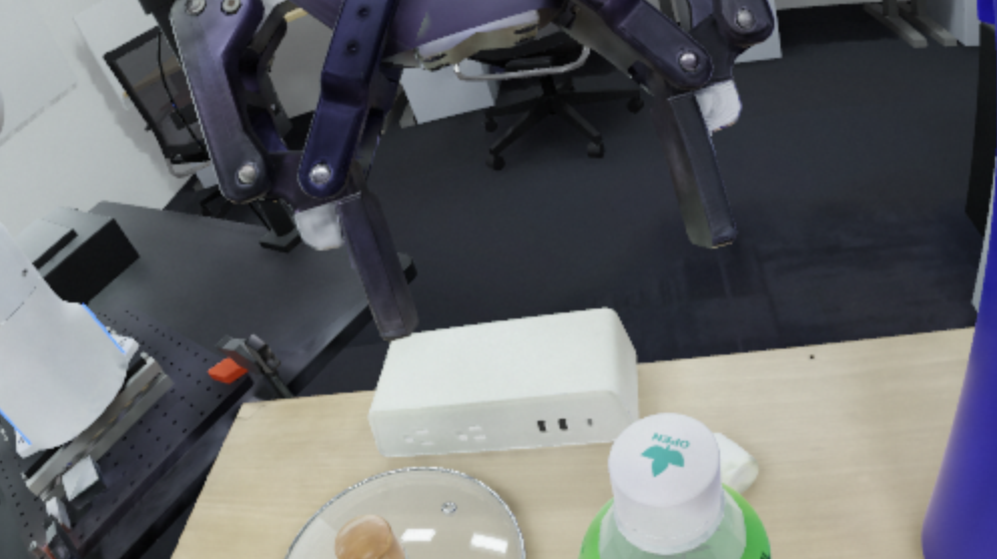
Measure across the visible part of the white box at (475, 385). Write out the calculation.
Real size: about 17.9 cm
Opposite edges: (375, 394), (637, 372)
Apparent size = sqrt((637 - 375)^2 + (394 - 372)^2) = 263 px
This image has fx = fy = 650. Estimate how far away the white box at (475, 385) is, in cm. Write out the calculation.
Distance = focal length * real size / apparent size = 650 * 17.9 / 263 = 44.2 cm
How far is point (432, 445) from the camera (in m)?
0.45
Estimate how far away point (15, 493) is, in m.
0.67
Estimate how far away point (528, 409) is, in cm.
40.5
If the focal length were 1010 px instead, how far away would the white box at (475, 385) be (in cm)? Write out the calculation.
Distance = focal length * real size / apparent size = 1010 * 17.9 / 263 = 68.7 cm
